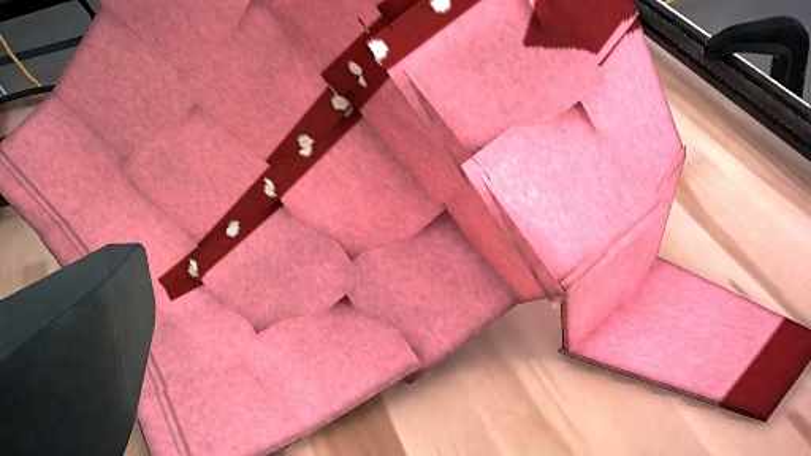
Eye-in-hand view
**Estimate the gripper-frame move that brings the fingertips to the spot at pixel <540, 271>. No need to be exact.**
0.06 m to the right / 0.16 m down / 0.28 m forward.

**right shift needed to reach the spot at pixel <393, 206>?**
No.

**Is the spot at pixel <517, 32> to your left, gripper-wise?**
No.

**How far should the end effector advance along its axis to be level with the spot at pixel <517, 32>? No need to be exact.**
Approximately 0.33 m.

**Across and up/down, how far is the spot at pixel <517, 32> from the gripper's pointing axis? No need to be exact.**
0.05 m to the right / 0.06 m down.

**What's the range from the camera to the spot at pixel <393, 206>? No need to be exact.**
Approximately 0.52 m.

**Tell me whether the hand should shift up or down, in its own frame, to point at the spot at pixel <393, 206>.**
Down.

